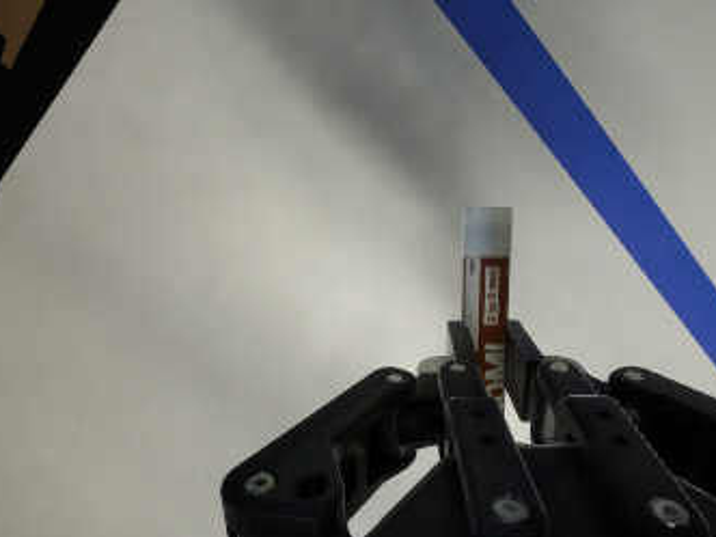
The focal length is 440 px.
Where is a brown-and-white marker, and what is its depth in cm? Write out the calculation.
Pixel: (492, 287)
Endpoints: (462, 310), (508, 310)
Size in the image = 508 - 462 = 46 px
Actual size ~ 1.7 cm
Depth = focal length * actual size / size in the image = 440 * 1.7 / 46 = 16.3 cm
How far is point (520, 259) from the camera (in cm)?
23.1
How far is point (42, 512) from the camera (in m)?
0.301
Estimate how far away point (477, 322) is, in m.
0.157
